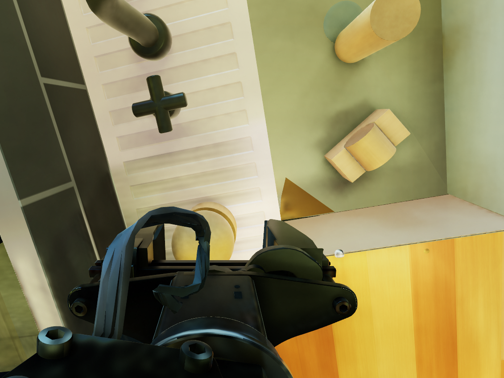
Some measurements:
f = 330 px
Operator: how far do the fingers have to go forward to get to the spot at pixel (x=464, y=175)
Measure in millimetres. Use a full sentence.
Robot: Measured along the approach axis, the fingertips are short of the spot at pixel (x=464, y=175) by 106 millimetres.
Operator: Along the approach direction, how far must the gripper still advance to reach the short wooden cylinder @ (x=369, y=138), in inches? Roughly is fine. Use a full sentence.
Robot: In the pointing direction, the distance still to close between the jaws and the short wooden cylinder @ (x=369, y=138) is 4 inches.
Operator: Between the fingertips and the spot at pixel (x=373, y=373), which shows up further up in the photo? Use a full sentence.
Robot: The fingertips are further up in the photo.
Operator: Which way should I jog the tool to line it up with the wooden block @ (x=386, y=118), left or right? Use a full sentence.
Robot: Compared with the jaws, the wooden block @ (x=386, y=118) is off to the right.
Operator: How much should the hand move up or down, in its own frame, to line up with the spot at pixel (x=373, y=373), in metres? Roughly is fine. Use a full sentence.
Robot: The up/down move of the end effector in its own frame that lines it up with the spot at pixel (x=373, y=373) is 0.13 metres down.
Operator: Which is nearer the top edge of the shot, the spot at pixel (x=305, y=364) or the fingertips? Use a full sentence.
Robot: The fingertips are nearer the top of the shot than the spot at pixel (x=305, y=364).
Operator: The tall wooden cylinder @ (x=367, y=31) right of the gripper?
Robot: yes
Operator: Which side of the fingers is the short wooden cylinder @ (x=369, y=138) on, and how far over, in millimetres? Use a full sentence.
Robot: The horizontal offset in the image from the tool tip to the short wooden cylinder @ (x=369, y=138) is 124 millimetres right.
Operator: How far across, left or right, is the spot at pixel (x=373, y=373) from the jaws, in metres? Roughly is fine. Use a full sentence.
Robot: With respect to the gripper tips, the lateral displacement of the spot at pixel (x=373, y=373) is 0.13 metres right.
